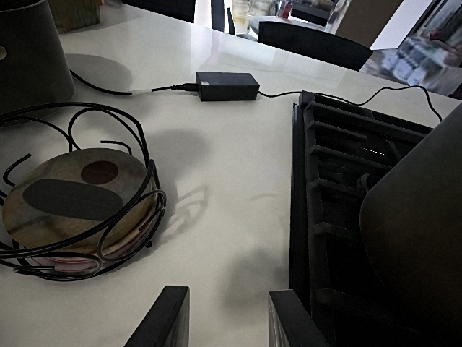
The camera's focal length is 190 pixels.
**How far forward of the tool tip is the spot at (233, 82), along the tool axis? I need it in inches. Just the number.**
10.4

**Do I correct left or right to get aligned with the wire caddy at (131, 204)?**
left

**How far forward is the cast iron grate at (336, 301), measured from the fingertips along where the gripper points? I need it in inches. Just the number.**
3.4

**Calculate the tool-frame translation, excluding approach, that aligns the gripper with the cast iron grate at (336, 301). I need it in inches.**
right 3.0 / down 1.7

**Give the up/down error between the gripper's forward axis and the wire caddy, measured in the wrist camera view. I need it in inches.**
up 1.2

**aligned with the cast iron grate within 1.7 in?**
no

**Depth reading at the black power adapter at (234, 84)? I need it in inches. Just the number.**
13.1

